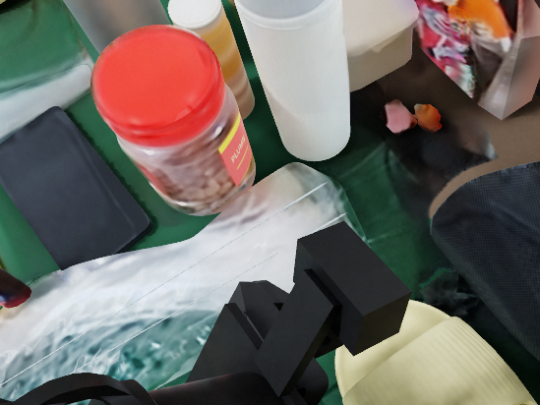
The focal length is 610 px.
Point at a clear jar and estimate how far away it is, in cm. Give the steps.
Pixel: (189, 180)
Edges: (148, 182), (247, 136)
Span in pixels = sqrt((247 - 148)^2 + (182 - 136)^2) = 109 px
True span: about 8.3 cm
Distance from the camera = focal length * true span / span in pixels = 610 * 8.3 / 109 = 46.4 cm
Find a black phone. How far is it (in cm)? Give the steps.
Pixel: (85, 207)
Edges: (28, 223), (107, 165)
Span in pixels = sqrt((107 - 28)^2 + (223 - 165)^2) = 98 px
True span: about 7.9 cm
Distance from the camera = focal length * true span / span in pixels = 610 * 7.9 / 98 = 49.2 cm
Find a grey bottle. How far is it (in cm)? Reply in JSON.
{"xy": [132, 2], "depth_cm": 44.7}
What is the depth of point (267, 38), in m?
0.370
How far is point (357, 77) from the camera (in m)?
0.521
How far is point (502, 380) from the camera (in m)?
0.380
